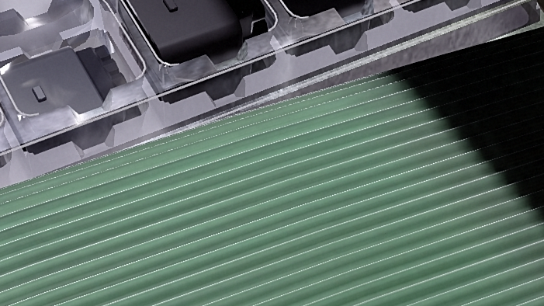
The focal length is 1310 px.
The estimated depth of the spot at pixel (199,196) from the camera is 39.5 cm.
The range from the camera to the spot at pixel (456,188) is 39.2 cm.
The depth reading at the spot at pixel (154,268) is 37.4 cm.
